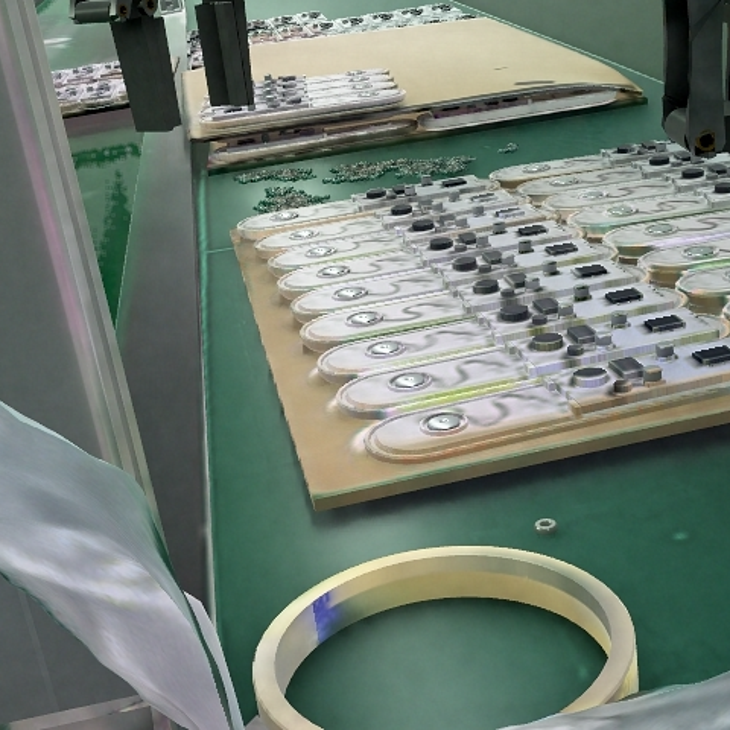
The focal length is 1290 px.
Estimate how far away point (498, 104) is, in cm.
90.9
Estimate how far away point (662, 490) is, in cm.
38.0
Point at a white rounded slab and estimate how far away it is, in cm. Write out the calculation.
Location: (233, 120)
Edge pixels: (199, 119), (404, 90)
Size in pixels = sqrt((404 - 199)^2 + (119 - 90)^2) = 207 px
True size: about 14.3 cm
Depth = focal length * true size / size in pixels = 1290 * 14.3 / 207 = 89.1 cm
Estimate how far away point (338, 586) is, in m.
0.329
